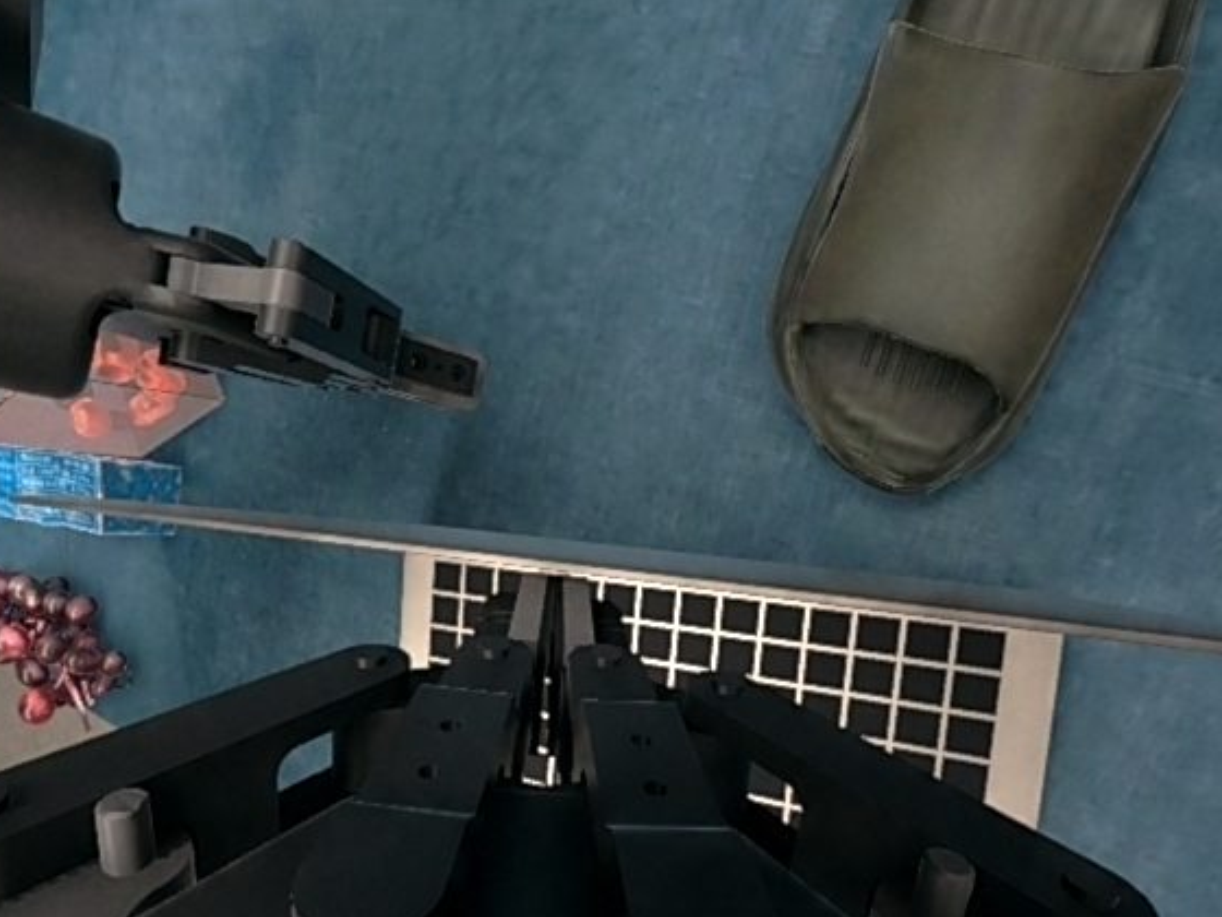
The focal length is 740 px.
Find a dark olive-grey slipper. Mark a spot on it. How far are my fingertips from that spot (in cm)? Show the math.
Where the fingertips would meet: at (551, 631), depth ≈ 15.5 cm
Dark olive-grey slipper: at (1024, 92), depth ≈ 22.6 cm
Ahead = object depth - fingertip depth = 22.6 - 15.5 = 7.1 cm
Right of the fingertips ≈ 14.3 cm
Down from the fingertips ≈ -15.5 cm
Total distance = sqrt(ahead^2 + right^2 + down^2) = sqrt(7.1^2 + 14.3^2 + (-15.5)^2) = 22.3 cm
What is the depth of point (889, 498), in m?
0.312
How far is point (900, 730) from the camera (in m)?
0.307
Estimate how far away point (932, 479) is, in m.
0.283
